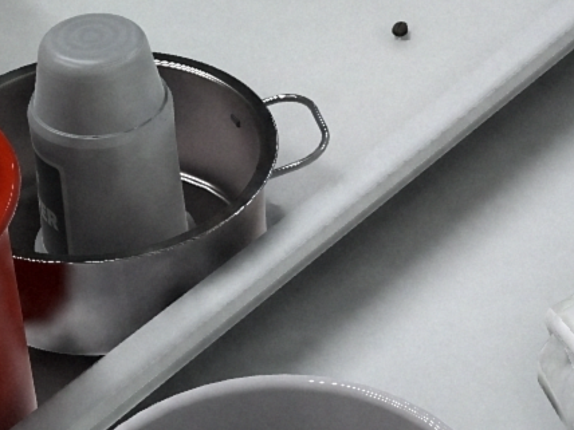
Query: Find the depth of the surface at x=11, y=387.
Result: 46 cm
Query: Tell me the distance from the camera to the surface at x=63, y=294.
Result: 49 cm
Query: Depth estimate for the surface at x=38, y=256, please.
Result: 48 cm
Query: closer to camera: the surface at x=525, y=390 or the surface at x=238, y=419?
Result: the surface at x=238, y=419
